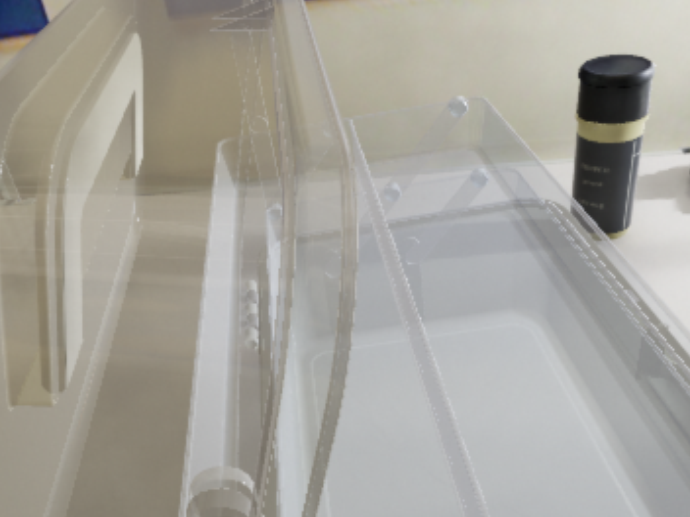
[request] Depth of the spot at pixel (x=532, y=130) from the viewer? (in centimeters)
[reply] Looks like 61.9 cm.
[request] Do you think the spot at pixel (x=516, y=30) or the small black bottle at (x=616, y=161) is closer to the camera?
[reply] the small black bottle at (x=616, y=161)
[request] How far back from the lens is the spot at pixel (x=685, y=265)? (in centimeters)
[reply] It's about 42.5 cm away.
[request] Estimate how far from the lens the spot at pixel (x=669, y=110) is. (in centimeters)
[reply] 60.2 cm or so.
